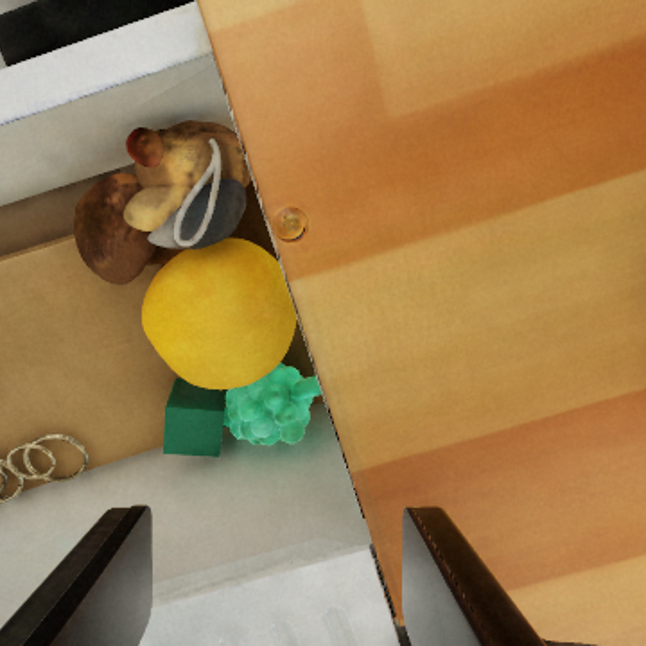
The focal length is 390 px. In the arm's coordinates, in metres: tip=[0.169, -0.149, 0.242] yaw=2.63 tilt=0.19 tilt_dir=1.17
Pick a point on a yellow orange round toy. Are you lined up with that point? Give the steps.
Yellow orange round toy: at (214, 334)
Where the gripper would land: (284, 336)
Gap right in the image ~ -0.025 m
Gap up in the image ~ 0.019 m
Image right, in the arm's axes = (cos(yaw), sin(yaw)) = (cos(2.63), sin(2.63)) = (-0.872, 0.490)
Image up, in the arm's axes = (-sin(yaw), cos(yaw)) = (-0.490, -0.872)
Move = gap right * image right + gap up * image up = -0.025 * (-0.872, 0.490) + 0.019 * (-0.490, -0.872) = (0.012, -0.029) m
Goal = tip + move = (0.169, -0.149) + (0.012, -0.029) = (0.181, -0.178) m
Length of the move = sqrt(0.012**2 + (-0.029)**2) = 0.031 m
Lined up (within 0.02 m)? 0.031 >= 0.02, so no
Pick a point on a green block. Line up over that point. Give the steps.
Green block: at (187, 404)
Where the gripper would land: (284, 336)
Gap right in the image ~ -0.048 m
Gap up in the image ~ -0.029 m
Image right, in the arm's axes = (cos(yaw), sin(yaw)) = (cos(2.63), sin(2.63)) = (-0.872, 0.490)
Image up, in the arm's axes = (-sin(yaw), cos(yaw)) = (-0.490, -0.872)
Move = gap right * image right + gap up * image up = -0.048 * (-0.872, 0.490) + (-0.029) * (-0.490, -0.872) = (0.056, 0.002) m
Goal = tip + move = (0.169, -0.149) + (0.056, 0.002) = (0.225, -0.147) m
Length of the move = sqrt(0.056**2 + 0.002**2) = 0.056 m
Lined up before moving (within 0.02 m)? 0.056 >= 0.02, so no
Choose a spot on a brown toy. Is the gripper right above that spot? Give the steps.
Brown toy: at (196, 191)
Where the gripper would land: (284, 336)
Gap right in the image ~ -0.030 m
Gap up in the image ~ 0.069 m
Image right, in the arm's axes = (cos(yaw), sin(yaw)) = (cos(2.63), sin(2.63)) = (-0.872, 0.490)
Image up, in the arm's axes = (-sin(yaw), cos(yaw)) = (-0.490, -0.872)
Move = gap right * image right + gap up * image up = -0.030 * (-0.872, 0.490) + 0.069 * (-0.490, -0.872) = (-0.008, -0.075) m
Goal = tip + move = (0.169, -0.149) + (-0.008, -0.075) = (0.161, -0.224) m
Length of the move = sqrt((-0.008)**2 + (-0.075)**2) = 0.075 m
Lined up (within 0.02 m)? 0.075 >= 0.02, so no
